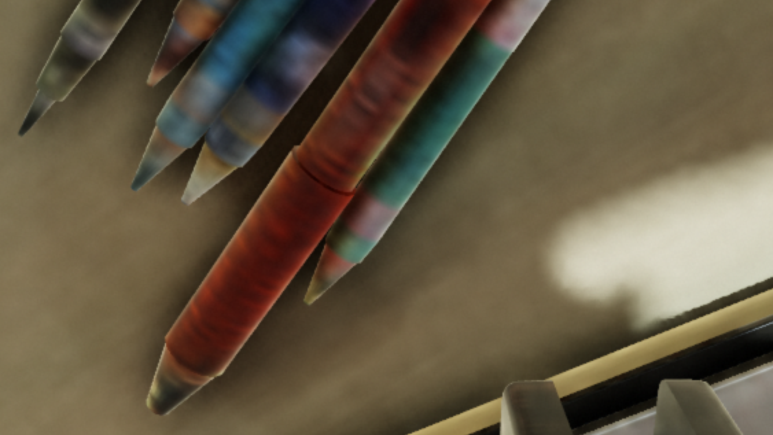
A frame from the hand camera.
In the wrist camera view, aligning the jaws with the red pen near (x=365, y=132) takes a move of 3.6 cm to the left and 3.9 cm up.
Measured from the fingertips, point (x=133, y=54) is 10.1 cm away.
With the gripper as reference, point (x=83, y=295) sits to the left.
